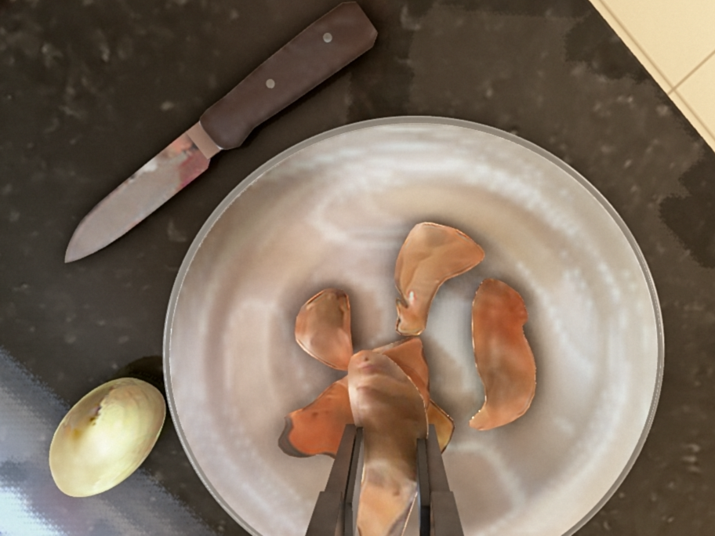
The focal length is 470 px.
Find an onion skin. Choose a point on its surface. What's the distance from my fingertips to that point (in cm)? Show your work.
Where the fingertips would meet: pixel (390, 443), depth ≈ 18.0 cm
Onion skin: pixel (419, 275), depth ≈ 21.2 cm
Ahead = object depth - fingertip depth = 21.2 - 18.0 = 3.2 cm
Right of the fingertips ≈ 1.3 cm
Down from the fingertips ≈ -6.2 cm
Straight-line distance = √(ahead² + right² + down²) = √(3.2² + 1.3² + (-6.2)²) = 7.1 cm
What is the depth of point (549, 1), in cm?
21.3
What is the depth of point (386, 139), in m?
0.191
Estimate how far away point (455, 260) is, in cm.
20.8
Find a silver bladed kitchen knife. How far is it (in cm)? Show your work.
Location: (132, 199)
Edges: (70, 239), (366, 16)
Apparent span = √((366 - 70)² + (239 - 16)²) = 371 px
Physical span ≈ 17.5 cm
Depth = focal length × physical span / apparent span = 470 × 17.5 / 371 = 22.2 cm
